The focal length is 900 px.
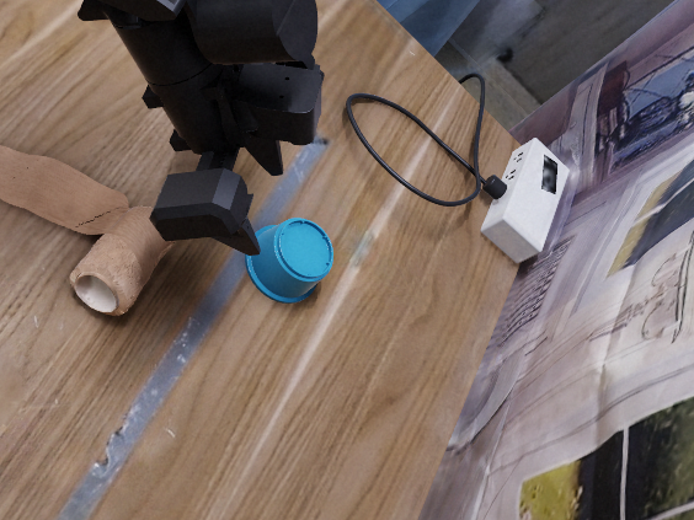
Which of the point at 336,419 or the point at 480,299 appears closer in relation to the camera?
the point at 336,419

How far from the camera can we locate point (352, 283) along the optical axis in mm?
877

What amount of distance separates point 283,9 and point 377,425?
0.416 meters

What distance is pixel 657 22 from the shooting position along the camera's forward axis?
1.096 m

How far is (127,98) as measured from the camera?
81.0 centimetres

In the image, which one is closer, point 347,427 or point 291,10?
point 291,10

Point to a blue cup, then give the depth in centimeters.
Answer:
(299, 263), 79.9 centimeters

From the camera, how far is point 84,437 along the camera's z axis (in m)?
0.688

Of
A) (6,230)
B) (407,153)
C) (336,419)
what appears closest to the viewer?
(6,230)

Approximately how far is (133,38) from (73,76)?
0.213m

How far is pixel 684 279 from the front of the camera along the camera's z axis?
63.0 centimetres

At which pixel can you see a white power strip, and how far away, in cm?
(544, 175), 103.3 cm

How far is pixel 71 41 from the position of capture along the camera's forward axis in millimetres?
800

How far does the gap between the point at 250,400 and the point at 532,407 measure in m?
0.238

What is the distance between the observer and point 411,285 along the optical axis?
3.011 feet

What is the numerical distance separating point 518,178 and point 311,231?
30.0 cm

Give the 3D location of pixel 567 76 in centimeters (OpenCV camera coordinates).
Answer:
(59.1, -49.1, 237.6)

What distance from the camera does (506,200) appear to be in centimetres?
99.1

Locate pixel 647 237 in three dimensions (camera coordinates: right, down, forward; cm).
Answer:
(26.1, -1.9, 76.4)
